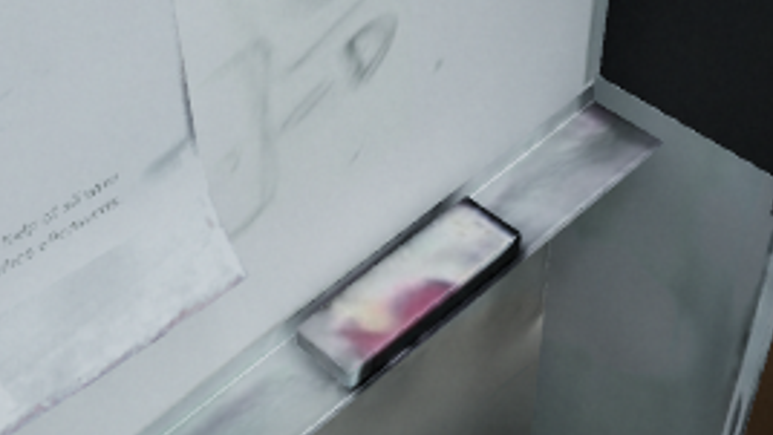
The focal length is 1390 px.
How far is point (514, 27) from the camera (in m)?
0.807
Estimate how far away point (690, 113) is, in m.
0.868
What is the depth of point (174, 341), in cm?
73.6
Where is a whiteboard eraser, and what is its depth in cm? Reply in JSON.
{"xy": [361, 326], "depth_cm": 79.4}
